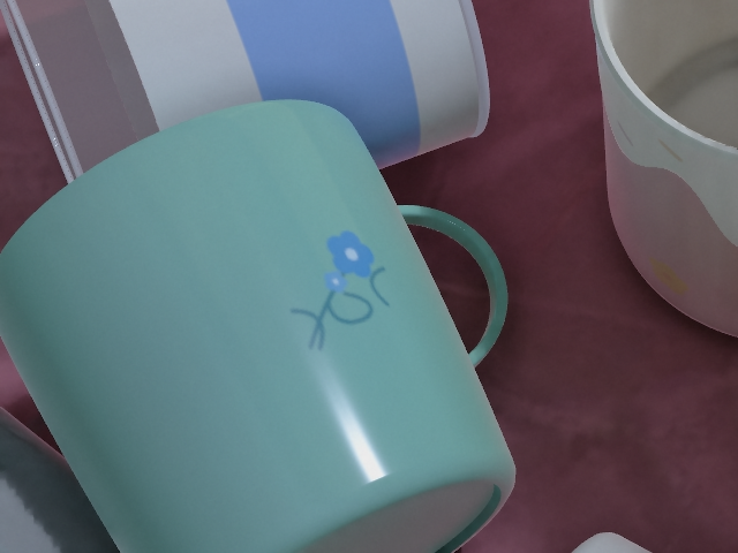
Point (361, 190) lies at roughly 0.44 metres from the camera.
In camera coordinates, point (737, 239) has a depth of 0.44 metres.
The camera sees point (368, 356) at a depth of 0.42 metres.
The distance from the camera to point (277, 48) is 0.47 metres.
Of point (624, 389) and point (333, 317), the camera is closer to point (333, 317).
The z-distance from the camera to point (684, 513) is 0.47 metres.
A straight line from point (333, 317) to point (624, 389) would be 0.09 metres long.
